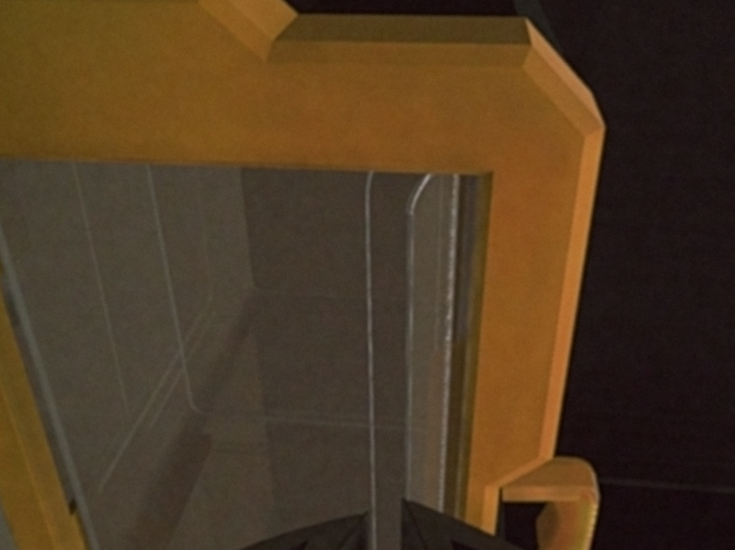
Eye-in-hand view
How much distance separates the camera from the spot at pixel (594, 110)?
(A) 5 centimetres
(B) 10 centimetres
B
how far away is the spot at pixel (505, 398) from the camera in this shot
(A) 12 centimetres
(B) 22 centimetres
A
Quick check: how far is the spot at pixel (312, 61) from the spot at pixel (481, 234)?
3 centimetres
Depth estimate for the spot at pixel (312, 61), please.
(A) 24 centimetres
(B) 9 centimetres
(C) 6 centimetres
(D) 15 centimetres
B
From where this photo was taken, how far away is the spot at pixel (195, 91)?
(A) 10 centimetres
(B) 16 centimetres
A
